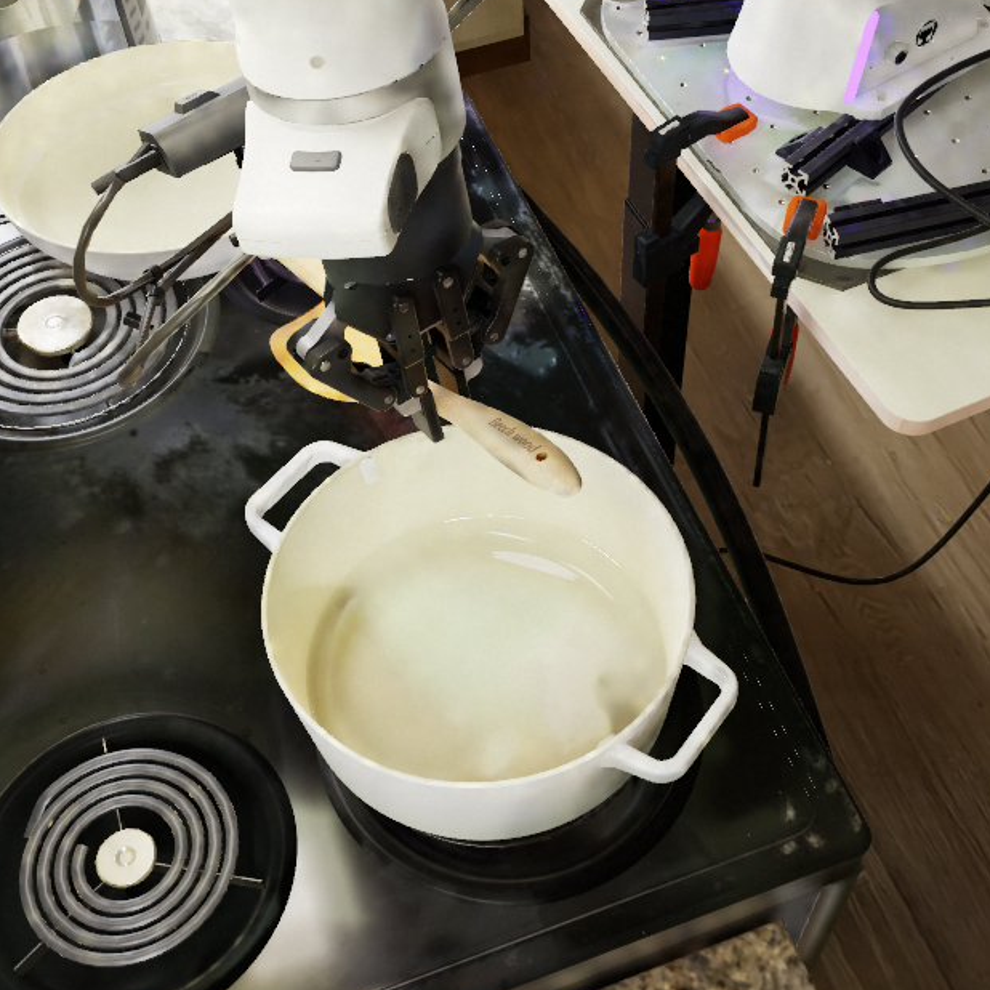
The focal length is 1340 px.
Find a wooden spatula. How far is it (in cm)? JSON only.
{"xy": [534, 446], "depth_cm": 62.5}
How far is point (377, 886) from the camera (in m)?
0.780
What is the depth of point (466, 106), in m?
1.184
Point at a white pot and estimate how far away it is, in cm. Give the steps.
Location: (523, 694)
Edge pixels: (283, 692), (683, 539)
Span in the image = √((683 - 283)² + (692 - 539)²) = 428 px
Real span ≈ 24.9 cm
Depth = focal length × real span / span in the image = 1340 × 24.9 / 428 = 78.0 cm
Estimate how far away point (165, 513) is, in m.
0.942
